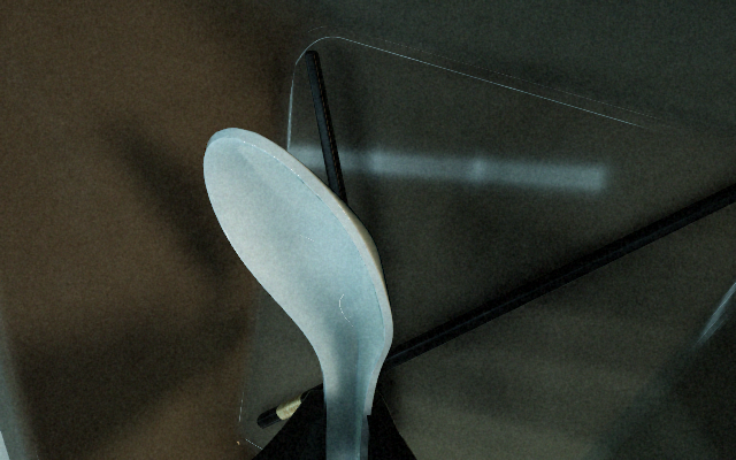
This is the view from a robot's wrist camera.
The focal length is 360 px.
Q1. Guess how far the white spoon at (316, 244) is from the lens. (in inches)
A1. Approximately 3.5 inches.

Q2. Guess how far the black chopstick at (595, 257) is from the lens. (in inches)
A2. Approximately 4.7 inches.

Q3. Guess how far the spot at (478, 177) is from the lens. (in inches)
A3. Approximately 4.9 inches.

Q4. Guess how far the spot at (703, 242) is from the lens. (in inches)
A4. Approximately 4.4 inches.

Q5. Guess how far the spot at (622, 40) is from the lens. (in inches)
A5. Approximately 2.9 inches.

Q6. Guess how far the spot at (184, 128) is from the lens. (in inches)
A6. Approximately 4.2 inches.

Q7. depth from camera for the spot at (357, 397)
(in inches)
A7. Approximately 4.2 inches.

